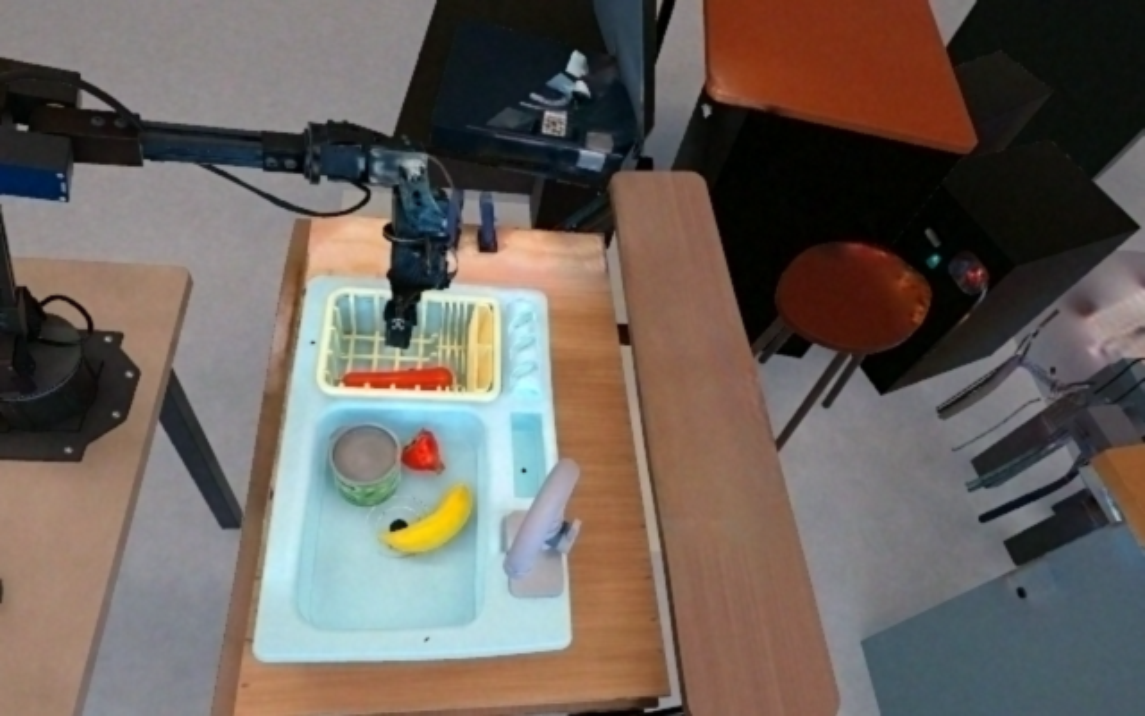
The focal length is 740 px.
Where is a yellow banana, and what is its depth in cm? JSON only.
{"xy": [455, 512], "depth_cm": 70.9}
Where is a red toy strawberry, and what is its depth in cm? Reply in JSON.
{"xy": [424, 453], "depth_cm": 72.2}
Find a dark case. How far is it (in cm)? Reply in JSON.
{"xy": [483, 110], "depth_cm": 119.1}
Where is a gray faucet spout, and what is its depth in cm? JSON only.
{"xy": [564, 475], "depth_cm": 51.8}
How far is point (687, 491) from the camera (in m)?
0.719
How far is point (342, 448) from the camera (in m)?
0.701
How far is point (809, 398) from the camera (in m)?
1.608
